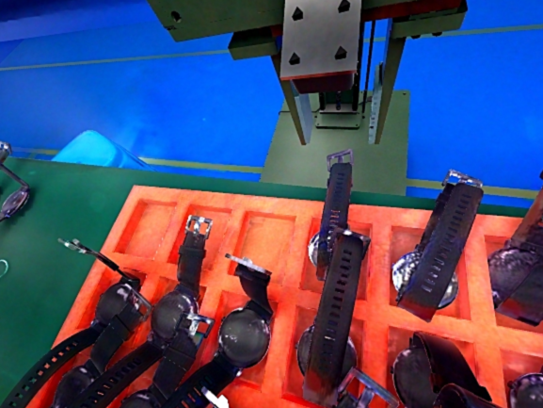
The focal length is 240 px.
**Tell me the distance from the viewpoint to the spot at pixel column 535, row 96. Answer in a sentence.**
I'd say 1027 mm.

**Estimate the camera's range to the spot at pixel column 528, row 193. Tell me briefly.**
872 mm from the camera.

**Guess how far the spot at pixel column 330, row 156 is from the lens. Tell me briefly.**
249 mm from the camera.

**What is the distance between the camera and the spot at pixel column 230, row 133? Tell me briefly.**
Roughly 1425 mm.

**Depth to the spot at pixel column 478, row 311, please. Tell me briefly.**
Close to 161 mm.

